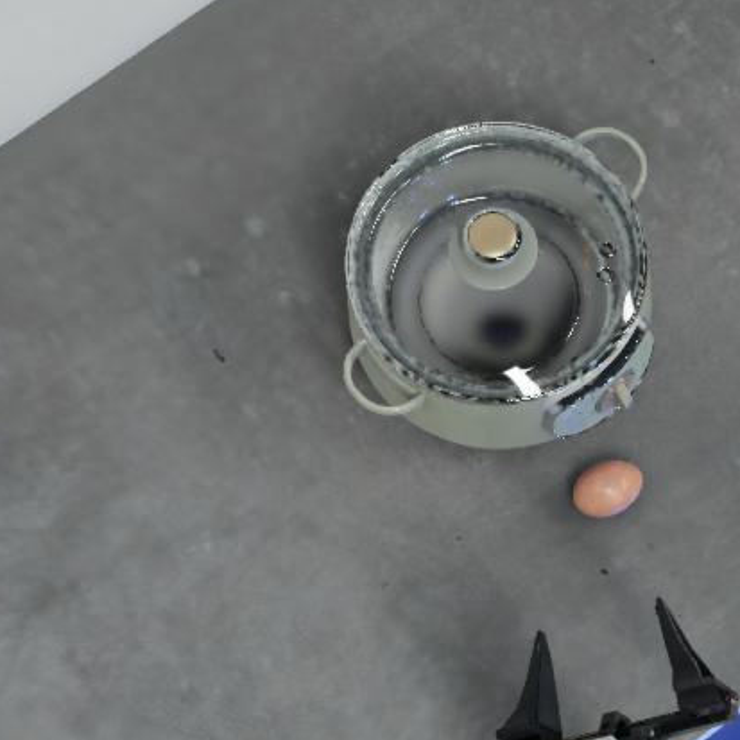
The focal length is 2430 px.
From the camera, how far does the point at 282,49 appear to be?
2.13m

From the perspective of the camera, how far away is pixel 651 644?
1.94 m

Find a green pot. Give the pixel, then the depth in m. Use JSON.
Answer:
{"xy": [561, 409], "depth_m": 1.888}

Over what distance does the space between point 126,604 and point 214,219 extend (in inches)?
13.51

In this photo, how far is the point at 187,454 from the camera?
202.0cm

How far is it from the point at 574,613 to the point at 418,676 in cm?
13.5

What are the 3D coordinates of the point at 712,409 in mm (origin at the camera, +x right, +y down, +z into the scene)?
(281, 32, 1997)

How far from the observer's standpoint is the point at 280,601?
6.478ft

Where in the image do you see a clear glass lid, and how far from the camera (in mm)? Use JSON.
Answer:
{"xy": [468, 215], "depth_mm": 1891}

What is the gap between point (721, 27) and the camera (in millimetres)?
2105

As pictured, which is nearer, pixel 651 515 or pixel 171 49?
pixel 651 515

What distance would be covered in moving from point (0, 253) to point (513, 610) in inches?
21.28

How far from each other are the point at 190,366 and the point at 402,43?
0.34 meters

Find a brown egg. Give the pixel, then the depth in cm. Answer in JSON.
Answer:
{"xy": [606, 493], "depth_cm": 194.0}

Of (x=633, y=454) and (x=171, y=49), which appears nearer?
(x=633, y=454)

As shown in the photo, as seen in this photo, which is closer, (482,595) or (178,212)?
(482,595)

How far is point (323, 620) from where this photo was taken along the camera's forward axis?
196.6 centimetres

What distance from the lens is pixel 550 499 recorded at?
1984 mm

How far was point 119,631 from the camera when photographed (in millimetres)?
1977

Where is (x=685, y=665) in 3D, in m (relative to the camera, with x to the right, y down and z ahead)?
(0.213, 0.200, 1.641)
